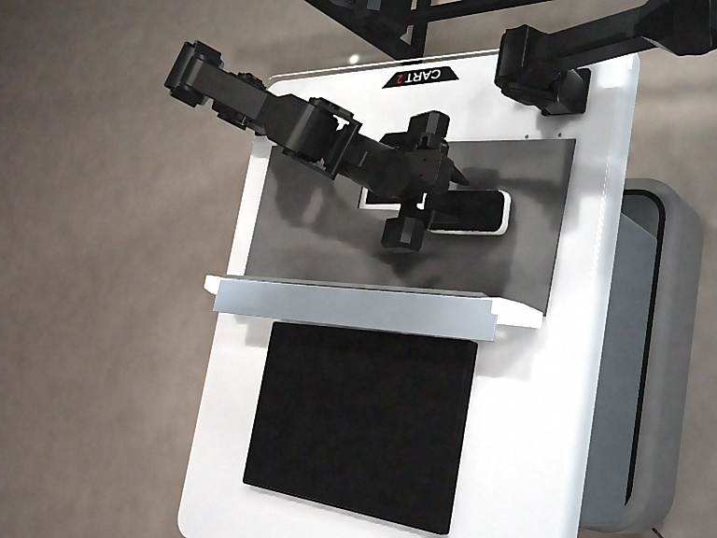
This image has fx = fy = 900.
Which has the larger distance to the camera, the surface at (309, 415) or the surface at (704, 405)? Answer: the surface at (704, 405)
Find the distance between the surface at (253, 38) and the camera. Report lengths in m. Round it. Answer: 2.9 m
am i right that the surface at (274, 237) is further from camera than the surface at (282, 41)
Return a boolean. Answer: false
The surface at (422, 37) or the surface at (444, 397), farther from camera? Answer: the surface at (422, 37)
